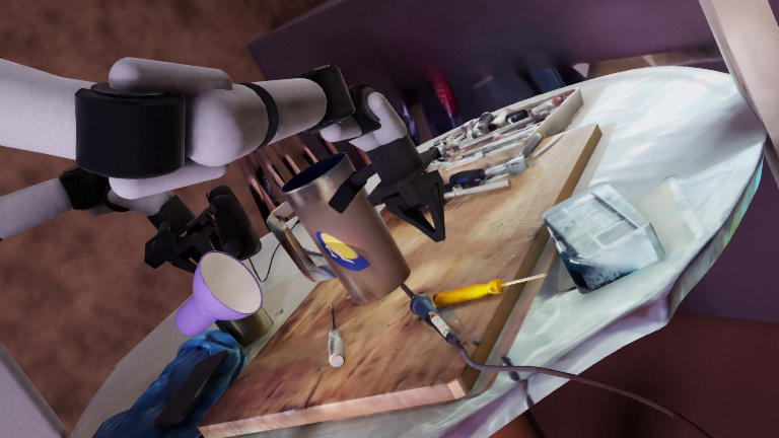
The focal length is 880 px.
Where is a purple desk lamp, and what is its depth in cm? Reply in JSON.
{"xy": [216, 294], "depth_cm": 125.2}
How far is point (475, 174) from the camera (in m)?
1.531
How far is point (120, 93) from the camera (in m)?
0.699
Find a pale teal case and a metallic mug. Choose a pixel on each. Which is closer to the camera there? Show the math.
Pale teal case: at (581, 228), depth ≈ 109.4 cm
Metallic mug: at (375, 263), depth ≈ 128.1 cm
Compare the depths: 109.4 < 128.1
Closer to the camera: pale teal case
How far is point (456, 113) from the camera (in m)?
2.572
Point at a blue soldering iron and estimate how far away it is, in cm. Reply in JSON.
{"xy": [433, 319], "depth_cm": 109.1}
